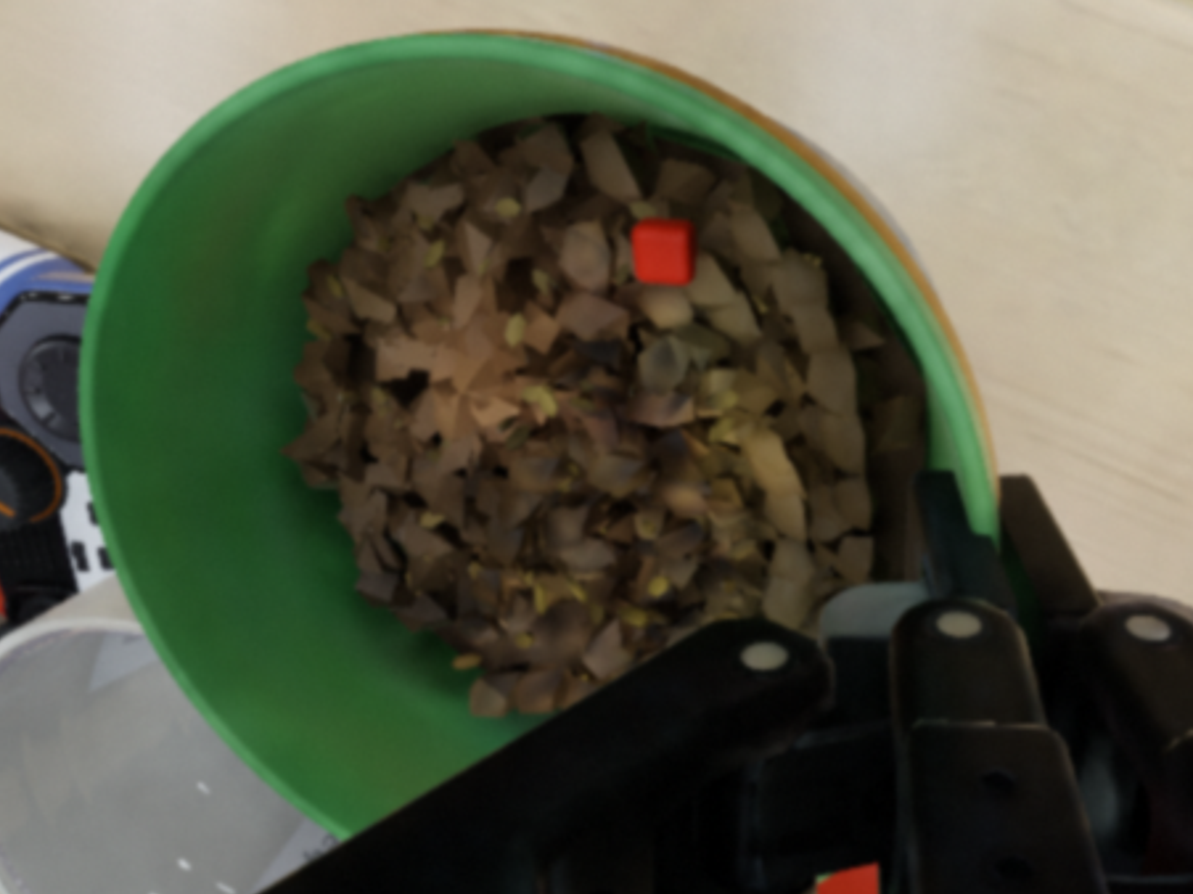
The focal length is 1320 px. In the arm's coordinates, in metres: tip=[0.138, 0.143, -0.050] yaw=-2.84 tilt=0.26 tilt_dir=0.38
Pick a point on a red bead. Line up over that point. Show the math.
Red bead: at (657, 263)
Where the gripper would land: (966, 526)
Gap right in the picture ≈ -0.042 m
Gap up in the picture ≈ 0.030 m
Picture right, in the arm's axes = (cos(yaw), sin(yaw)) = (cos(-2.84), sin(-2.84)) = (-0.955, -0.297)
Picture up, in the arm's axes = (-sin(yaw), cos(yaw)) = (0.297, -0.955)
Move = gap right · picture right + gap up · picture up = -0.042 · (-0.955, -0.297) + 0.030 · (0.297, -0.955) = (0.049, -0.016) m
New position = tip + move = (0.138, 0.143) + (0.049, -0.016) = (0.187, 0.127) m
Distance to move = √(0.049² + (-0.016)²) = 0.052 m
Lined up to begin with (within 0.02 m)? 0.052 ≥ 0.02, so no
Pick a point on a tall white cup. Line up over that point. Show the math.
Tall white cup: at (107, 604)
Where the gripper would land: (966, 526)
Gap right in the picture ≈ -0.147 m
Gap up in the picture ≈ -0.045 m
Picture right, in the arm's axes = (cos(yaw), sin(yaw)) = (cos(-2.84), sin(-2.84)) = (-0.955, -0.297)
Picture up, in the arm's axes = (-sin(yaw), cos(yaw)) = (0.297, -0.955)
Move = gap right · picture right + gap up · picture up = -0.147 · (-0.955, -0.297) + (-0.045) · (0.297, -0.955) = (0.127, 0.087) m
New position = tip + move = (0.138, 0.143) + (0.127, 0.087) = (0.265, 0.230) m
Distance to move = √(0.127² + 0.087²) = 0.154 m
Lined up to begin with (within 0.02 m)? 0.154 ≥ 0.02, so no
